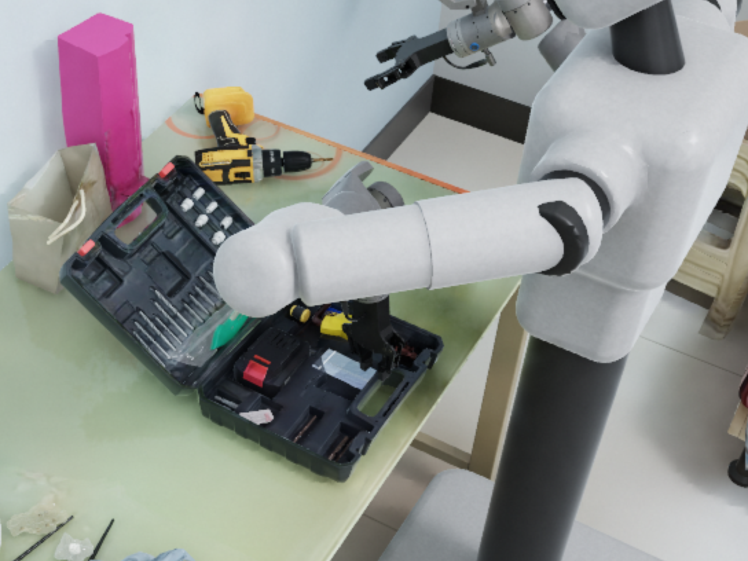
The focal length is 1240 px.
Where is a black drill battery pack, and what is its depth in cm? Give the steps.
Pixel: (279, 347)
Opposite edges: (251, 345), (291, 378)
Size in pixels = sqrt((291 - 251)**2 + (378 - 345)**2) = 52 px
Physical size ~ 7.3 cm
Distance = focal length * physical size / size in pixels = 1240 * 7.3 / 52 = 174.1 cm
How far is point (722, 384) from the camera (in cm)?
280.8
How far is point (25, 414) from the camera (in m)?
1.729
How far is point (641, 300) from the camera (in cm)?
145.2
